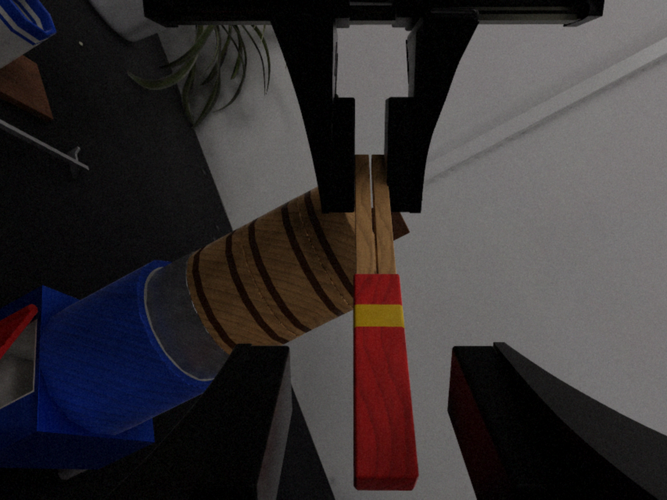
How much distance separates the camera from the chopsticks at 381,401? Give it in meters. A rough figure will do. The camera is 0.11 meters from the chopsticks at 381,401.
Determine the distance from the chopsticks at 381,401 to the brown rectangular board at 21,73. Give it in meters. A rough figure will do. The distance is about 0.51 meters.
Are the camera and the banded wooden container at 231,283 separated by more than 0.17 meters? Yes
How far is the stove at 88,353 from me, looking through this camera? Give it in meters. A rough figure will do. 0.24 meters or so.
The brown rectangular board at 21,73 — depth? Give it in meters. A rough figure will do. Looks like 0.45 meters.
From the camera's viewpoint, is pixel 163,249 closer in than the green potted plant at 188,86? Yes
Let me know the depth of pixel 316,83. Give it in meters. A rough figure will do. Estimated at 0.16 meters.
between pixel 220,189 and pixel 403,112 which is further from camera I think pixel 220,189.
